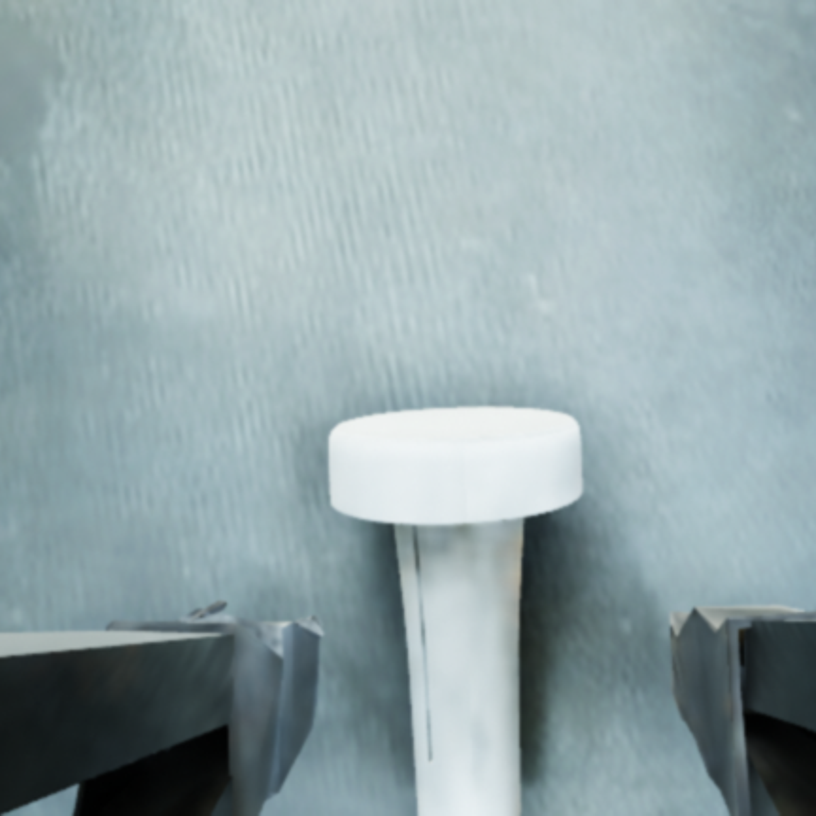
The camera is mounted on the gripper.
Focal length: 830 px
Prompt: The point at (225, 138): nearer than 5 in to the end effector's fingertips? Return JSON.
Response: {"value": true}

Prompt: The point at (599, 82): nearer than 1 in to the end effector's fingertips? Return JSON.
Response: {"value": false}

